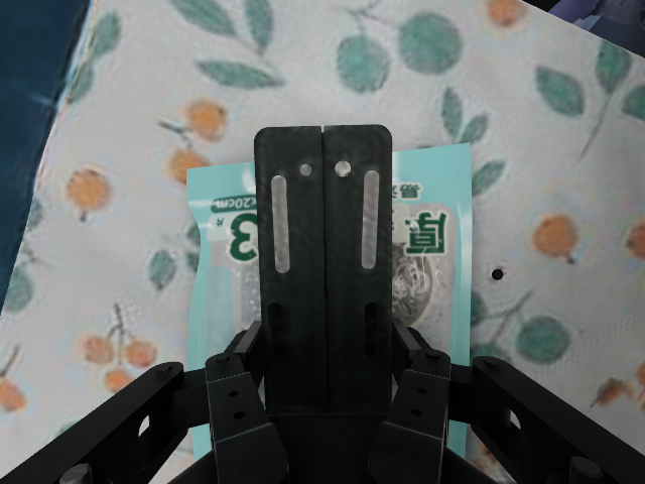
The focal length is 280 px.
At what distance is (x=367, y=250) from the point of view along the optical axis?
0.127 m

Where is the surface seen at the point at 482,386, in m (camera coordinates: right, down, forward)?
(0.052, 0.047, 0.092)

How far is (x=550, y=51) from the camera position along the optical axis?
0.503ft

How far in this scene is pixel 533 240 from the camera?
16.4 centimetres

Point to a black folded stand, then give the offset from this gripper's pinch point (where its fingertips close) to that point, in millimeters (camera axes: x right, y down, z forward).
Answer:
(318, 227), offset (-4, -56, -19)

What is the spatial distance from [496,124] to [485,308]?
10.6 cm

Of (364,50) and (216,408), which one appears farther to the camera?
(364,50)

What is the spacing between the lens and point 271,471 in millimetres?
50

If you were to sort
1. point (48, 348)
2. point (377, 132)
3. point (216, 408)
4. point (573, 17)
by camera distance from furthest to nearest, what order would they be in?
point (573, 17), point (48, 348), point (377, 132), point (216, 408)

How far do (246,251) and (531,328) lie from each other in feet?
0.568

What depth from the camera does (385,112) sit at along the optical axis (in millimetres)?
158

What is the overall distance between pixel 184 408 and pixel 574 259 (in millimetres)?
211

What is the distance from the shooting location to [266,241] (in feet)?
0.419

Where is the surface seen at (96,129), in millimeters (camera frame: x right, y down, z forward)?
(-130, -64, 161)

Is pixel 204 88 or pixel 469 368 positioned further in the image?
pixel 204 88

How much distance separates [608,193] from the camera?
160 mm

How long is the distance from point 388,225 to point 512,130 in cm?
10.0

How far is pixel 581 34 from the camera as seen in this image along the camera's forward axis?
0.153 meters
